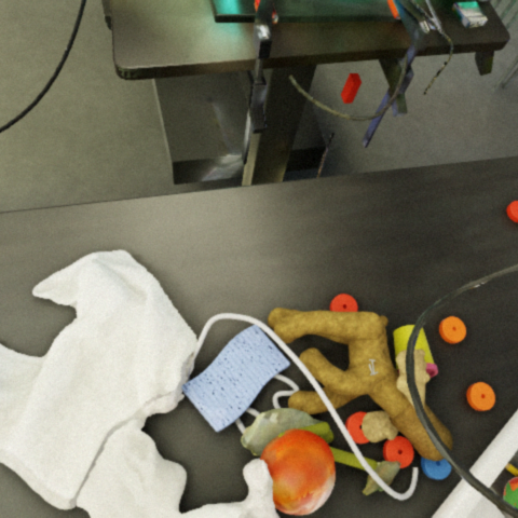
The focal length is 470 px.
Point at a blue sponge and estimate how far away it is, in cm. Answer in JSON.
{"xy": [223, 404], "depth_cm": 50.0}
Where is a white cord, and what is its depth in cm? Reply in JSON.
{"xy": [344, 433], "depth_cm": 47.9}
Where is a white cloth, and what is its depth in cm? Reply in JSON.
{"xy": [105, 352], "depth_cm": 49.3}
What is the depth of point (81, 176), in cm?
135.8
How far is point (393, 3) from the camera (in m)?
0.67
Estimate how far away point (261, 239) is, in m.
0.61
